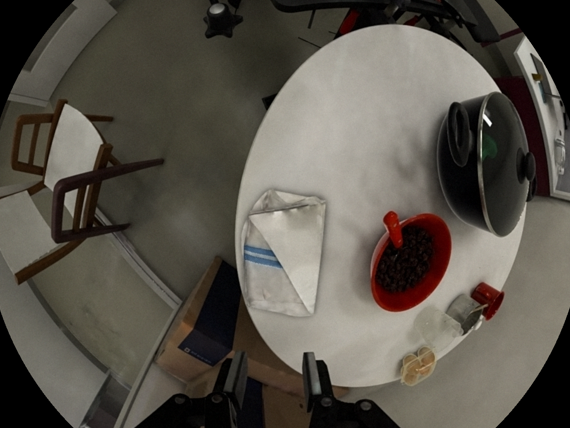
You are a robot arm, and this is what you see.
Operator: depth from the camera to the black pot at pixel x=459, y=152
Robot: 6.8 in
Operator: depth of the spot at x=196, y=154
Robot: 37.3 in
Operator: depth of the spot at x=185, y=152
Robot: 37.0 in
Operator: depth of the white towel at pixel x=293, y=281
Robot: 11.4 in
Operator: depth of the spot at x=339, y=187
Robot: 11.0 in
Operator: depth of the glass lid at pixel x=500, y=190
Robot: 7.0 in
